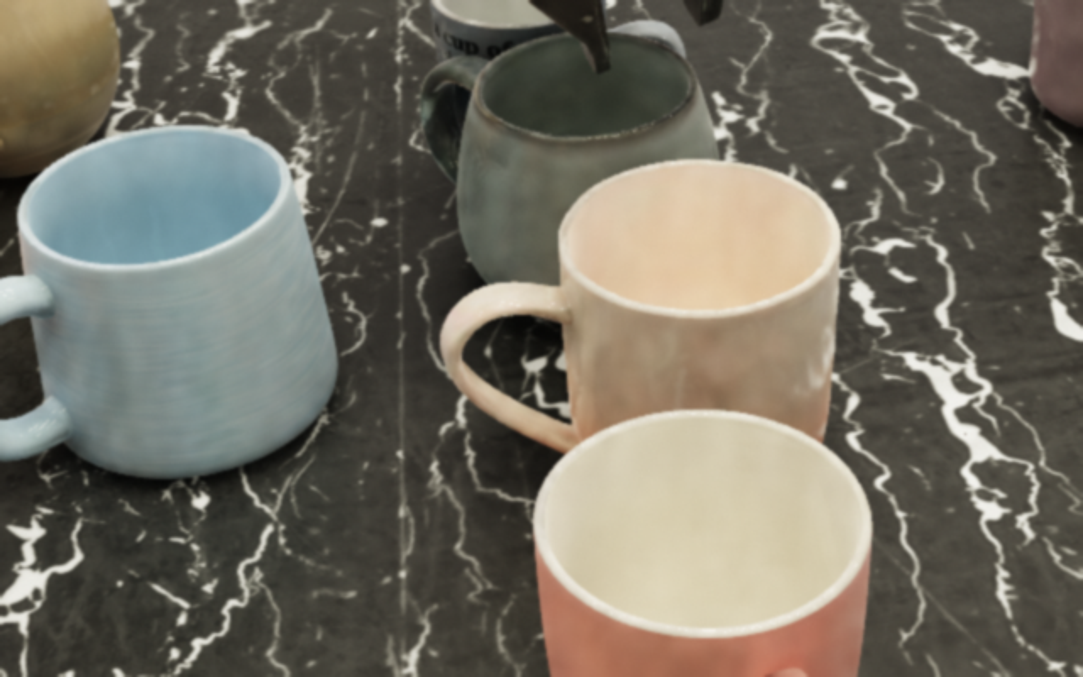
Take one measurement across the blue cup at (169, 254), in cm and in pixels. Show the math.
Real span: about 12.6 cm
Endpoints: (169, 125), (169, 478)
Span in pixels = 478 - 125 = 353 px
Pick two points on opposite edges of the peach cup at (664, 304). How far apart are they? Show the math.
Real span: about 11.9 cm
Endpoints: (448, 315), (837, 297)
Span in pixels = sqrt((837 - 448)^2 + (315 - 297)^2) = 389 px
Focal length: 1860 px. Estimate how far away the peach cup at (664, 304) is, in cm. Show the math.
Distance = focal length * real span / span in pixels = 1860 * 11.9 / 389 = 56.9 cm
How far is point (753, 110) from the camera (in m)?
0.812
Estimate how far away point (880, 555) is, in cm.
58.7
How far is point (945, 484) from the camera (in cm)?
61.2
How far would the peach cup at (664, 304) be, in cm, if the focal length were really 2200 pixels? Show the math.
Distance = focal length * real span / span in pixels = 2200 * 11.9 / 389 = 67.3 cm
